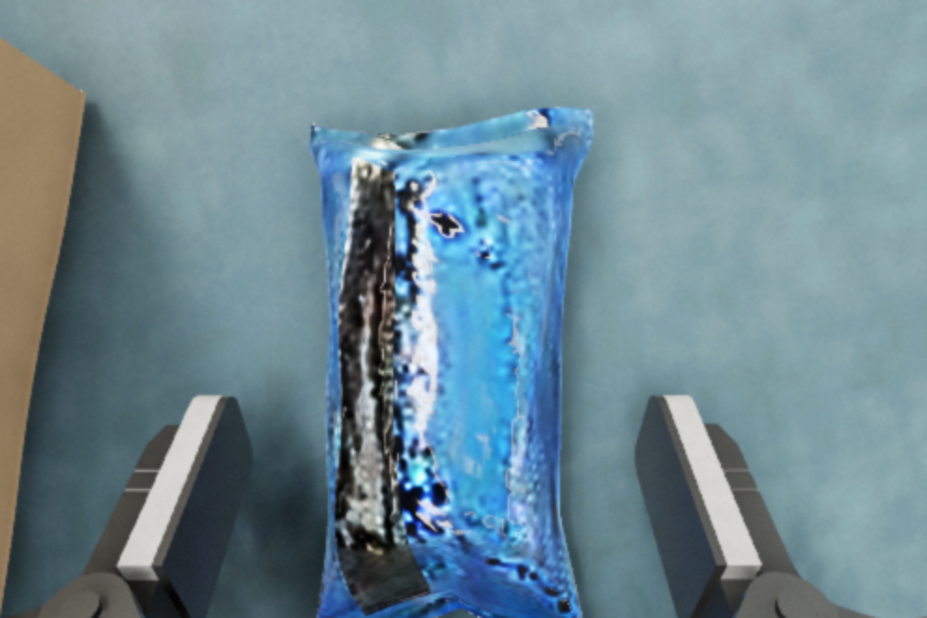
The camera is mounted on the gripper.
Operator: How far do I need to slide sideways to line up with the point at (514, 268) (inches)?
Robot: 0.5 right
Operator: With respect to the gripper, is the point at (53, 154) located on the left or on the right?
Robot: left
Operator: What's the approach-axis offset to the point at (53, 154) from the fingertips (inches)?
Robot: 1.7
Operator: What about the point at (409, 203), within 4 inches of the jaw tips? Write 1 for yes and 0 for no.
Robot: 1
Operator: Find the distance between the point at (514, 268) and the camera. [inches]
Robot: 4.5
